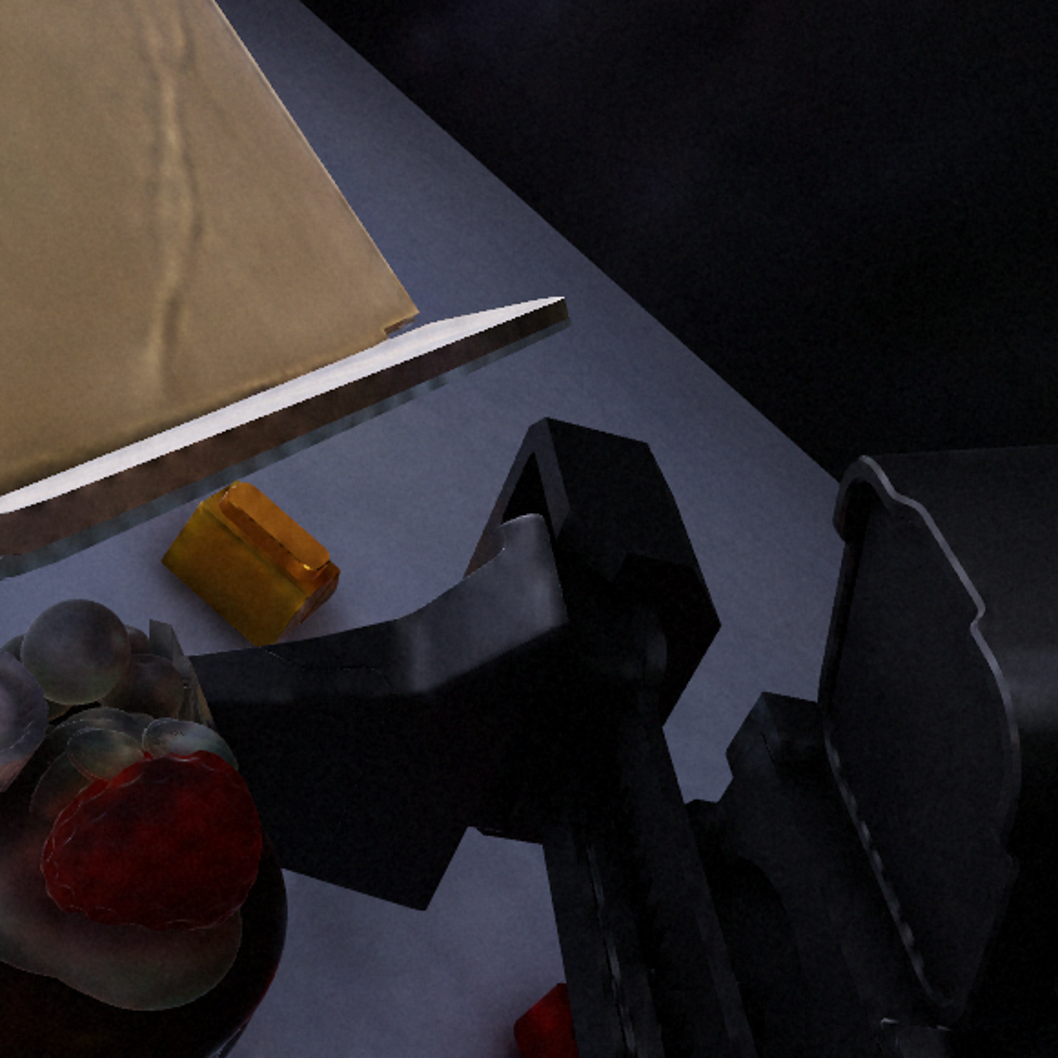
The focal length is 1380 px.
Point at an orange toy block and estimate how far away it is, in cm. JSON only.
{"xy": [235, 527], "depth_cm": 30.0}
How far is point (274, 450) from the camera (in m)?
0.08
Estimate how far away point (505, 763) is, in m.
0.20
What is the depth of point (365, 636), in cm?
19.0
